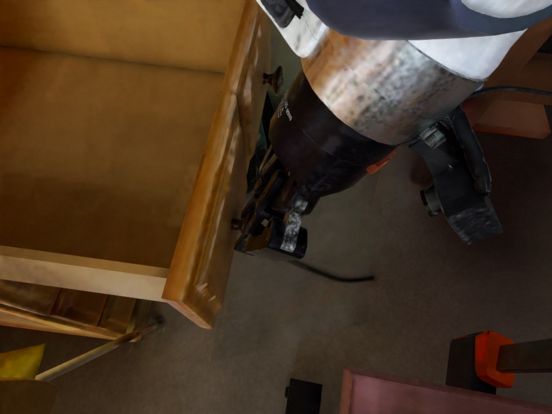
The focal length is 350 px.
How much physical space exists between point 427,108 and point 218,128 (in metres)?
0.17

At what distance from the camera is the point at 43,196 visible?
0.39 metres

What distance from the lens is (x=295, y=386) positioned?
717 millimetres

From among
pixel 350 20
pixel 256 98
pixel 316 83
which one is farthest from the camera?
pixel 256 98

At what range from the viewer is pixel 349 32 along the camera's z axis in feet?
0.29

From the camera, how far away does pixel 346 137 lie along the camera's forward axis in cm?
18.5

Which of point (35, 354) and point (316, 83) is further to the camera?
point (35, 354)

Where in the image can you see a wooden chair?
(39, 398)

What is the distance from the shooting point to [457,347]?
0.825 feet

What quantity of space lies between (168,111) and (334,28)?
1.286 feet

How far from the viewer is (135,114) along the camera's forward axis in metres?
0.44

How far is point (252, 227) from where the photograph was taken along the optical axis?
0.912ft

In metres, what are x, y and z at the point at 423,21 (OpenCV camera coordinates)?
(0.032, -0.041, 0.076)

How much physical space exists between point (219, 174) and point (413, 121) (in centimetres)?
14.9

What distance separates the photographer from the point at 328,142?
0.19m

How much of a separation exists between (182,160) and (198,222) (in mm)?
191

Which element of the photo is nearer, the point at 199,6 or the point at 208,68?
the point at 199,6

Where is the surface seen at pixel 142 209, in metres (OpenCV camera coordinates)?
(-0.148, 0.003, 0.383)
